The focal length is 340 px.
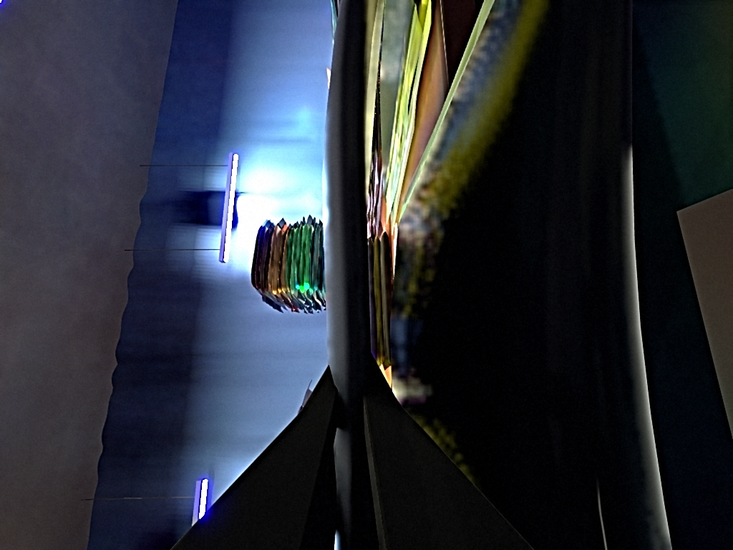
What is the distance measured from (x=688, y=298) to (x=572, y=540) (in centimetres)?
40.0

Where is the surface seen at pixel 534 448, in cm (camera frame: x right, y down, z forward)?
(3.6, 3.8, 7.4)

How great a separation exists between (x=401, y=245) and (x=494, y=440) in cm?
25.5

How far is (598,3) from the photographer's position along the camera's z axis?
2.68 inches

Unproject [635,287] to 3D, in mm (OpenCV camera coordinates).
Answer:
(52, 2, 65)

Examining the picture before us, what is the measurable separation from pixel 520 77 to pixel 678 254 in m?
0.393

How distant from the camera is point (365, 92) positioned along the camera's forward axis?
90 mm

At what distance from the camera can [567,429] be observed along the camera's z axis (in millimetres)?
67

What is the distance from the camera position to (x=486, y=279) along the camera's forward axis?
3.86 inches

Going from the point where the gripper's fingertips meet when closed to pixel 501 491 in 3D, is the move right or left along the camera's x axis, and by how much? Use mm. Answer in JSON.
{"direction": "right", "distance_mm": 40}

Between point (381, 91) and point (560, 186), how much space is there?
0.571 meters

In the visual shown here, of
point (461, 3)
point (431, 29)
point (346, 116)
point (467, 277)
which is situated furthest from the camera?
point (431, 29)

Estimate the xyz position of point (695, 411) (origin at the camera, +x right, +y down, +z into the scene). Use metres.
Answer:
(0.328, 0.136, 0.340)

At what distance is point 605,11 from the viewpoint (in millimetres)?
68

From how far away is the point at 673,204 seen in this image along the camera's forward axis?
360mm

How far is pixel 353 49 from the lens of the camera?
3.33 inches

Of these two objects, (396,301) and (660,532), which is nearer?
(660,532)

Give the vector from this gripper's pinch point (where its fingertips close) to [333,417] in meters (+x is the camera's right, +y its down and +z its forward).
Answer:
(-0.003, 0.002, -0.036)

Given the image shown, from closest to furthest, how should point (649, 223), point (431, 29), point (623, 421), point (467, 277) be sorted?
point (623, 421)
point (467, 277)
point (431, 29)
point (649, 223)

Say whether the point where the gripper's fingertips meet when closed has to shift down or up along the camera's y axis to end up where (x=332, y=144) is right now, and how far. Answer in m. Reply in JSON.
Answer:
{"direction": "up", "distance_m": 0.064}

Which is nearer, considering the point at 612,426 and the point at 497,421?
the point at 612,426

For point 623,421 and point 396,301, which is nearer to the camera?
point 623,421

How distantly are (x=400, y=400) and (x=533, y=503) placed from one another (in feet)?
0.739

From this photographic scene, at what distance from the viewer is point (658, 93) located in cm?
37.7

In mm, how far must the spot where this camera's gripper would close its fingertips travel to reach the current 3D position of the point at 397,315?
201

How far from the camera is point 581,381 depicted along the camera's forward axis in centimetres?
6.4

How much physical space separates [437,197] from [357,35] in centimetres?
10.3
